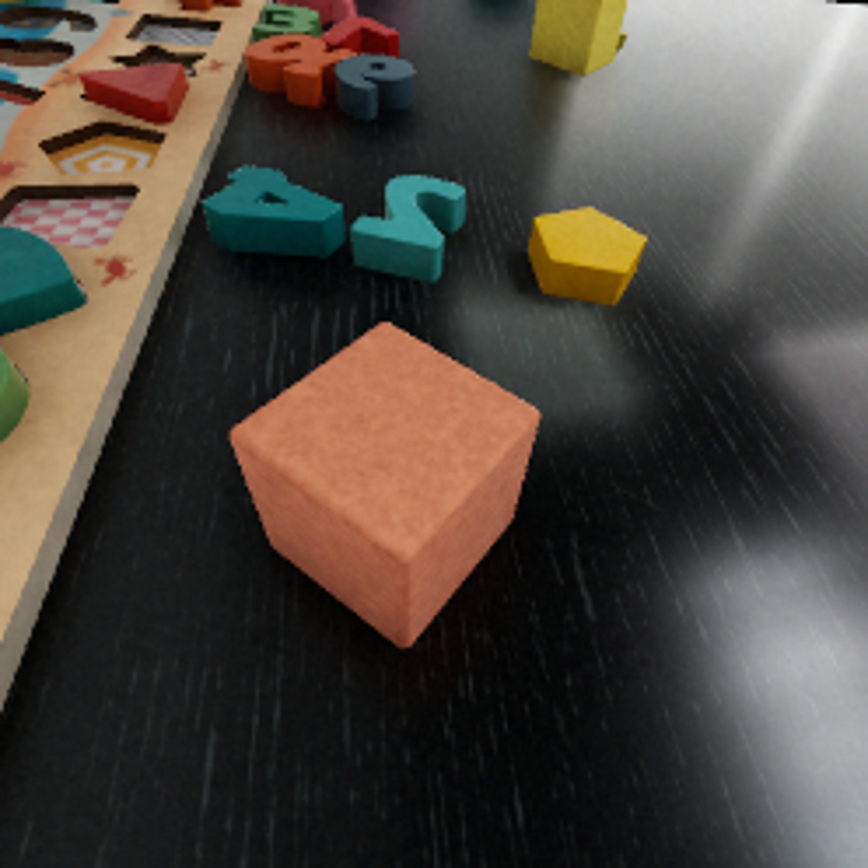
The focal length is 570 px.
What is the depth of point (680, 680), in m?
0.103
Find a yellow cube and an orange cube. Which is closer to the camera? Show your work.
Yellow cube: at (572, 12), depth: about 27.4 cm
Orange cube: at (376, 516), depth: about 7.7 cm
Depths: 7.7 < 27.4
Answer: orange cube
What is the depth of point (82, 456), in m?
0.112
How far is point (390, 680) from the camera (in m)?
0.097
